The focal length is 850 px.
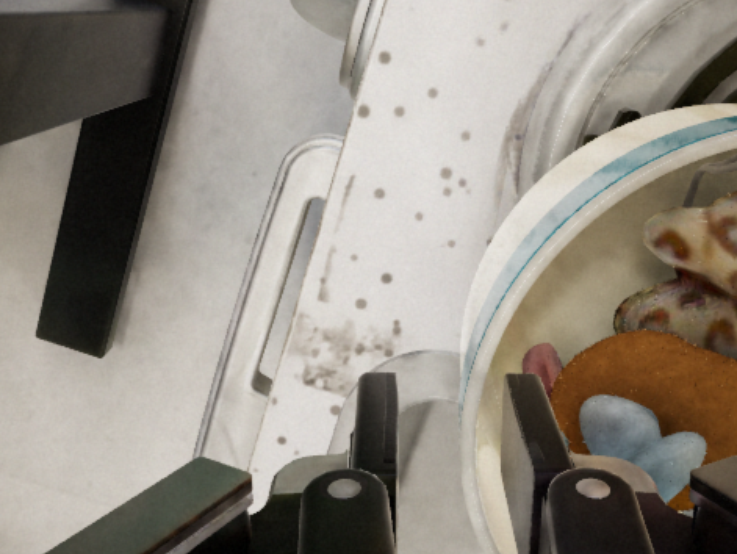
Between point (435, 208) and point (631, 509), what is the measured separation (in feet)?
0.433

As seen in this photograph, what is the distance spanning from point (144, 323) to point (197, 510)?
786 mm

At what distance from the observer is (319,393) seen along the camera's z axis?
0.250 meters

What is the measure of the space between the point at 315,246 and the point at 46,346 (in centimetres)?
71.8

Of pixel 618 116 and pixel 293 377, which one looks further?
pixel 293 377

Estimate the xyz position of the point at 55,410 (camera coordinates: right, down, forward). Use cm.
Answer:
(-32.5, 13.9, 90.0)

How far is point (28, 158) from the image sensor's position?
0.820 m

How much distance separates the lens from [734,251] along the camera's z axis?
0.555 ft

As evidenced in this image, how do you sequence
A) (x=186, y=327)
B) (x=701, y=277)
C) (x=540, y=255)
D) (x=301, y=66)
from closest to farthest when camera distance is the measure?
(x=540, y=255) < (x=701, y=277) < (x=301, y=66) < (x=186, y=327)

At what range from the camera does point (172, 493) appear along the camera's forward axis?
10.9 cm

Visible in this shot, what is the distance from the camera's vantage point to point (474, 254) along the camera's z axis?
0.768ft

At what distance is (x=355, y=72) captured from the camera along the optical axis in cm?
25.3

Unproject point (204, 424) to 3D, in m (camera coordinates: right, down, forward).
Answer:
(-0.078, 0.070, 0.407)

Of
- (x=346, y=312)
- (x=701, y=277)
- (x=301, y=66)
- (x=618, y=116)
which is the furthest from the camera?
(x=301, y=66)

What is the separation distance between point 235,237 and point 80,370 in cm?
22.0

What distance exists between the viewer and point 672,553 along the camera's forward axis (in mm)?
110

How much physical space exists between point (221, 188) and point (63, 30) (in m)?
0.308

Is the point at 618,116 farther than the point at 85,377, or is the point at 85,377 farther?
the point at 85,377

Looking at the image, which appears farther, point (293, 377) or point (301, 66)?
point (301, 66)

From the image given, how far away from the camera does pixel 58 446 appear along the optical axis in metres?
0.913

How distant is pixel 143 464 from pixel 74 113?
0.455m

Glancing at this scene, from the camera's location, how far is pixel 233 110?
0.793 m

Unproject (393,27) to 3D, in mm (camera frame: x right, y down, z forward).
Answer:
(6, -64, 217)
